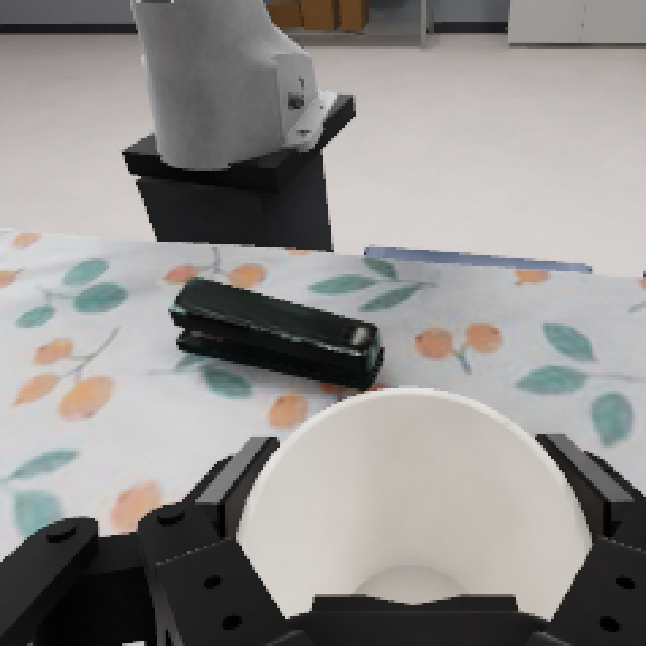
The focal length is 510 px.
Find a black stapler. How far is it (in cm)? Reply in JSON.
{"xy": [204, 316], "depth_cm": 27.0}
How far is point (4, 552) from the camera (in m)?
0.214
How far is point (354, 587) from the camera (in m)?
0.171
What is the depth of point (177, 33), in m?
0.414
